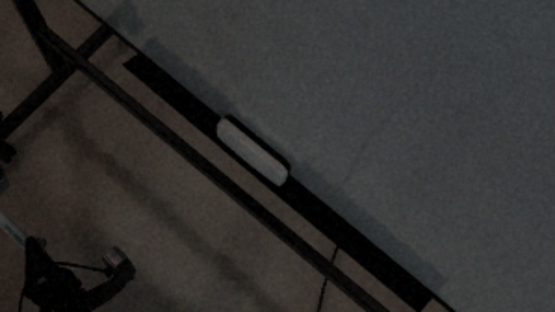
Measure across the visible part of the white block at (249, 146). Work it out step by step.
Actual size ≈ 13.2 cm
Edge pixels: (219, 122), (287, 177)
Apparent size = √((287 - 219)² + (177 - 122)²) = 87 px
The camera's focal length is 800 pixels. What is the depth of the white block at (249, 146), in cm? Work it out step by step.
Distance from the camera = focal length × actual size / apparent size = 800 × 13.2 / 87 = 121.4 cm
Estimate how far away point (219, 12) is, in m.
0.923
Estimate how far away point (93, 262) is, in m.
1.904
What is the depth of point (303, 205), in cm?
121.1
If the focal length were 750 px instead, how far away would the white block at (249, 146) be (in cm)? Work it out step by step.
Distance from the camera = focal length × actual size / apparent size = 750 × 13.2 / 87 = 113.8 cm
